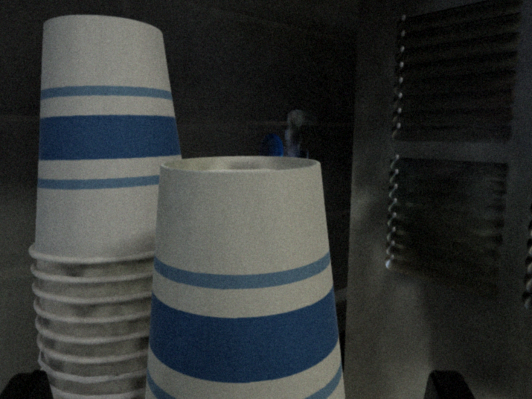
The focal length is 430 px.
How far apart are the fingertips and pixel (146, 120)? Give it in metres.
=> 0.132 m
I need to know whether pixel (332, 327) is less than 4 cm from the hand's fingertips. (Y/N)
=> N
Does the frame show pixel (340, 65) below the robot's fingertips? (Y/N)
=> N
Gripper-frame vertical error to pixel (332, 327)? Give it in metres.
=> down 0.021 m
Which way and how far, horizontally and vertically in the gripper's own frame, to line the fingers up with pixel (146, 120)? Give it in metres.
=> left 0.050 m and up 0.034 m
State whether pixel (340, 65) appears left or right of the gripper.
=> right
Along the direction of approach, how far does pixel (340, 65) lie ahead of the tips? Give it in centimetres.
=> 42.3 cm
